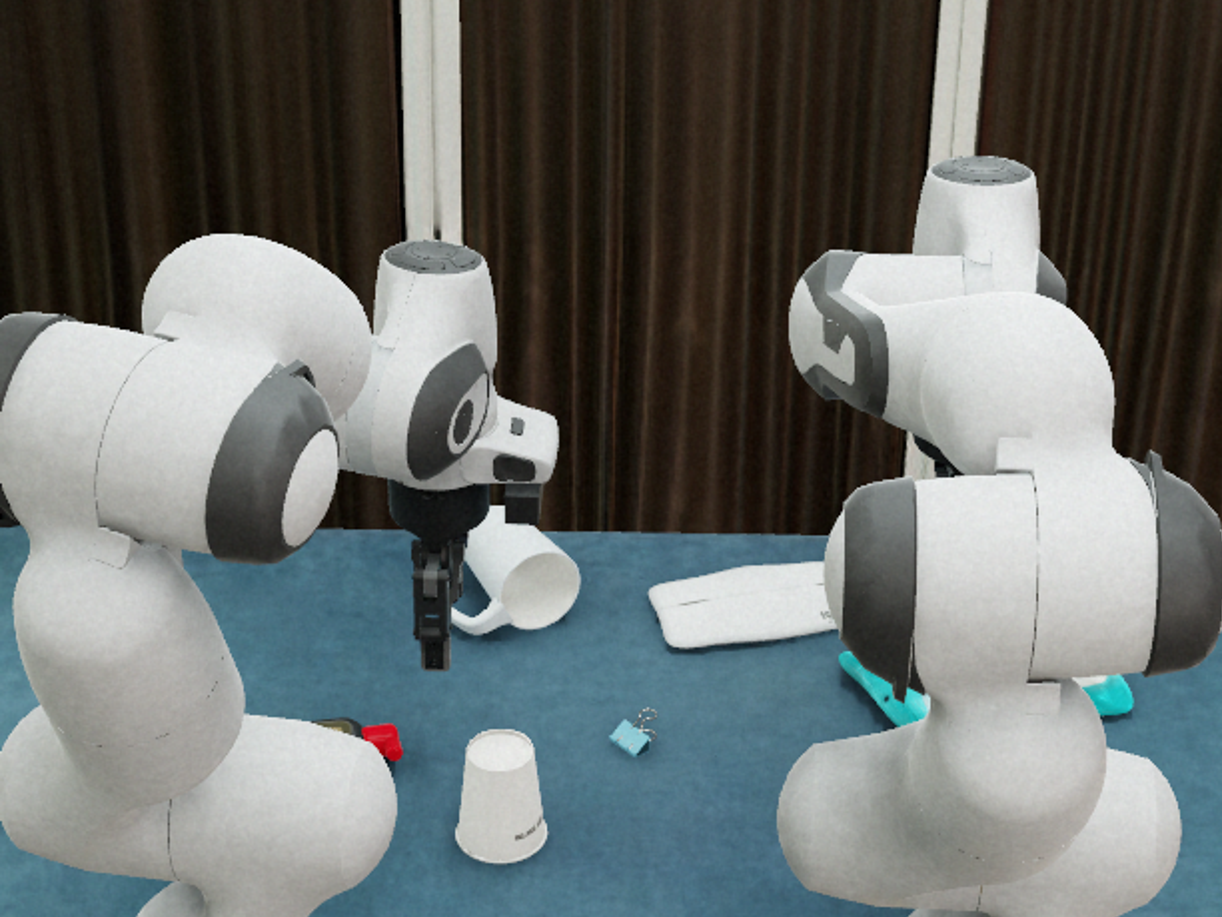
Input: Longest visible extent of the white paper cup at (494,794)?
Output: About 0.11 m
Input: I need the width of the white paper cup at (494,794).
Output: About 0.06 m
